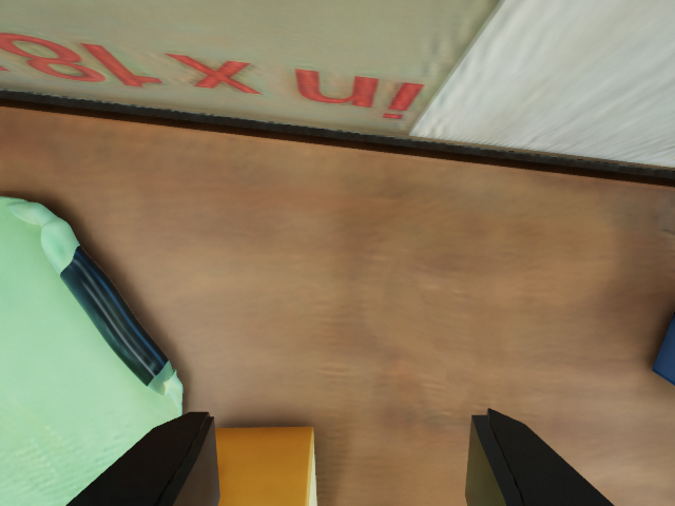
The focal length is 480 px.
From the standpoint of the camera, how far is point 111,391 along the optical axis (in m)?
0.172

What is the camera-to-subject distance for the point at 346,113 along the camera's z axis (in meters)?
0.142

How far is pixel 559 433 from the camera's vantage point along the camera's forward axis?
171mm

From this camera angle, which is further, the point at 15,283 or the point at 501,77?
the point at 15,283

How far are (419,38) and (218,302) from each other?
112 millimetres

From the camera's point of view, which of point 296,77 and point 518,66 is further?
point 296,77

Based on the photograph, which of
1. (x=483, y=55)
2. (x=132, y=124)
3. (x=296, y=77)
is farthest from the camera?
(x=132, y=124)

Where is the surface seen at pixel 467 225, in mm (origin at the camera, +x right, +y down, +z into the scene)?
(43, -9, 161)

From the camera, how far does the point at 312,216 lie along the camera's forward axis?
0.531 ft

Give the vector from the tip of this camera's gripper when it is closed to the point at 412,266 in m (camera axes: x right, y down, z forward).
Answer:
(0.025, -0.037, 0.058)

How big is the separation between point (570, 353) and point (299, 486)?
0.100m

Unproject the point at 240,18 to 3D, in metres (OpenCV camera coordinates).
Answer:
(-0.018, -0.043, 0.089)

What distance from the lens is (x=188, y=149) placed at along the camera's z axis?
0.160 meters

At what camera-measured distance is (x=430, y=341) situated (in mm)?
167

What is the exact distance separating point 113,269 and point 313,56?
4.25 inches

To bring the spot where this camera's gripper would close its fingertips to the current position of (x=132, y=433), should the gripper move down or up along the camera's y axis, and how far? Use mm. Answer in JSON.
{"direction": "down", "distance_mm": 23}

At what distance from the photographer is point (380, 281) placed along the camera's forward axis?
0.165m

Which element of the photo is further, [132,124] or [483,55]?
[132,124]

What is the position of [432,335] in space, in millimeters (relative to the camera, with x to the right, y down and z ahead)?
(33, 29, 167)

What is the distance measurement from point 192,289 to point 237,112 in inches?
2.43

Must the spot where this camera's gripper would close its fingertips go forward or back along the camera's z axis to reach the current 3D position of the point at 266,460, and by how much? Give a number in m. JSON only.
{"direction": "forward", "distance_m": 0.052}

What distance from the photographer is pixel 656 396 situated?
6.60 inches

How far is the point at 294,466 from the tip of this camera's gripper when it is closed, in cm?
5.8

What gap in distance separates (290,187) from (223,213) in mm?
25

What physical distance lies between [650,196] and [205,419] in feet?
0.493

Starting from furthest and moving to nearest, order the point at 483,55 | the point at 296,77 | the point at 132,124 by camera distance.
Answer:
the point at 132,124 > the point at 296,77 > the point at 483,55

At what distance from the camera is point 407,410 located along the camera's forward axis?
0.172 meters
